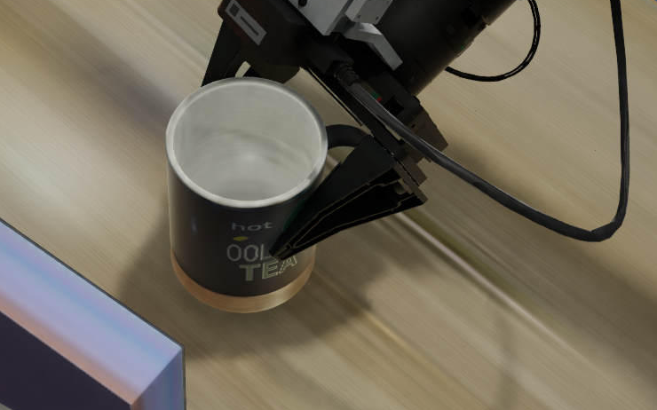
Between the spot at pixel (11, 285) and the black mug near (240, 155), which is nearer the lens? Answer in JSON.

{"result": "spot at pixel (11, 285)"}

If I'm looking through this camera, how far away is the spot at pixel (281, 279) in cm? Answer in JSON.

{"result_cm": 66.8}

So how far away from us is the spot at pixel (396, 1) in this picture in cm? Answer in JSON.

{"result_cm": 62.3}

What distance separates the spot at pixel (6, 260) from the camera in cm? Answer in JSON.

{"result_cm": 49.5}

